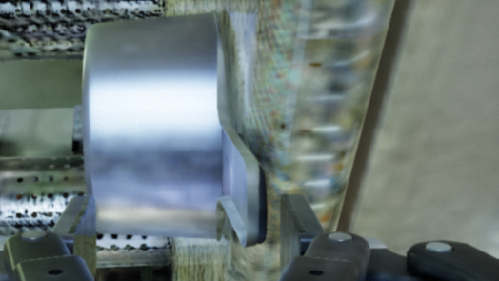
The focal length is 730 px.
To bring the fingertips to the silver measuring cup, the gripper must move 0.7 centimeters left, 1.5 centimeters up and 4.3 centimeters forward.
According to the wrist camera, pixel (399, 40) sits relative to the claw's center line at 5.0 centimeters up.
Pixel (247, 51) has a depth from the camera of 20.4 centimeters.
Depth aside, aligning with pixel (175, 118) needs a move of 0.5 centimeters left and 2.3 centimeters up.
From the viewpoint of this photo, pixel (399, 40) is 20.5 centimeters away.
The arm's lateral step to align the jaws with pixel (247, 51) is 1.6 centimeters right.
The left-right offset of pixel (399, 40) with respect to the end effector is 5.9 centimeters right.
The fingertips would draw level with pixel (175, 118) after a forward move of 4.4 centimeters.
